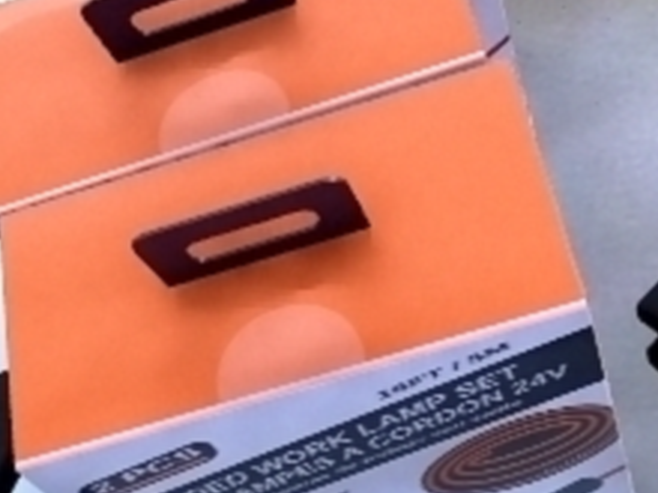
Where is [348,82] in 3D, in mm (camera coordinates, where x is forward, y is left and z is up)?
(274, -4, 31)

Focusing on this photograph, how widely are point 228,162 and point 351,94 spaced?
26 millimetres

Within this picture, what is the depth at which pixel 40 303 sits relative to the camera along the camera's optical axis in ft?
0.876

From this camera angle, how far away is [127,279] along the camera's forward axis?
0.265 metres

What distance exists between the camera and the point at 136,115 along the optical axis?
0.930 ft

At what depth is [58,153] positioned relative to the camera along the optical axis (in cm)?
28.4

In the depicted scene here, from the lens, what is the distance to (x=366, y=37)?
10.94 inches

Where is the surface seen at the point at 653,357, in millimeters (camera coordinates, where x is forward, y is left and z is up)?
(305, -68, -23)

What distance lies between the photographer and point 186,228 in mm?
242

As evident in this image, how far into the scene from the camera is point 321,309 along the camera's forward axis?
0.824 ft

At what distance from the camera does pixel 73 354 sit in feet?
0.853

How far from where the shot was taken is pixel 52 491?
0.261m

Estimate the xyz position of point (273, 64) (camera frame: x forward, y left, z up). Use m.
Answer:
(0.281, 0.011, 0.035)
